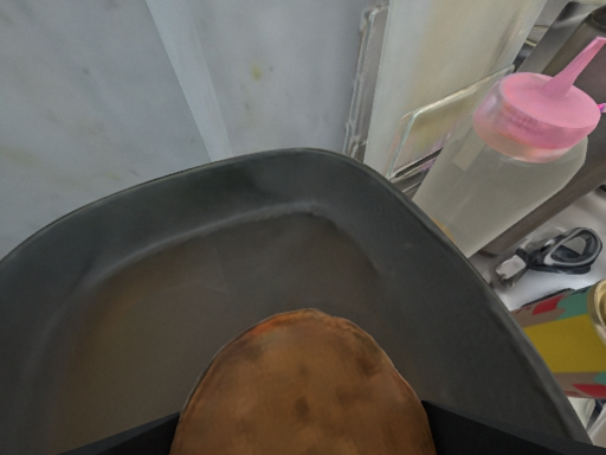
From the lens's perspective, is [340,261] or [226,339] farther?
[340,261]

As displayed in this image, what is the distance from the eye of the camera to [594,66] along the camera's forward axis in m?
0.173

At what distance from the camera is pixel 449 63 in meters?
0.276

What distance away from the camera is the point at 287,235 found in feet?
0.602

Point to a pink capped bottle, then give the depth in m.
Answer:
(501, 168), 0.152 m

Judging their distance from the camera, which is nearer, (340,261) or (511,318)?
(511,318)

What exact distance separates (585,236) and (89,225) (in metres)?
0.522

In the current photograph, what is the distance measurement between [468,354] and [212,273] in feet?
0.519

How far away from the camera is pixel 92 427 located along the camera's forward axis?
0.123 metres

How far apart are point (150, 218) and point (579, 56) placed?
0.268 meters

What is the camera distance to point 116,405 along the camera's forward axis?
0.127m

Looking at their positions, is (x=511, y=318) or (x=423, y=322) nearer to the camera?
(x=511, y=318)

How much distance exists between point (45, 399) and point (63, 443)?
0.025 m

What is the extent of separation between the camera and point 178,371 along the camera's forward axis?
0.136 metres

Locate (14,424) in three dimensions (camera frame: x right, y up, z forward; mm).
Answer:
(-138, -95, 117)

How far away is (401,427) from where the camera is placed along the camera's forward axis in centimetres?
6.8

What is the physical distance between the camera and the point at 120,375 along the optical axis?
13.5cm

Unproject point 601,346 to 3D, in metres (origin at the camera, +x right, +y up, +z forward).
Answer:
(0.170, -0.068, 0.139)
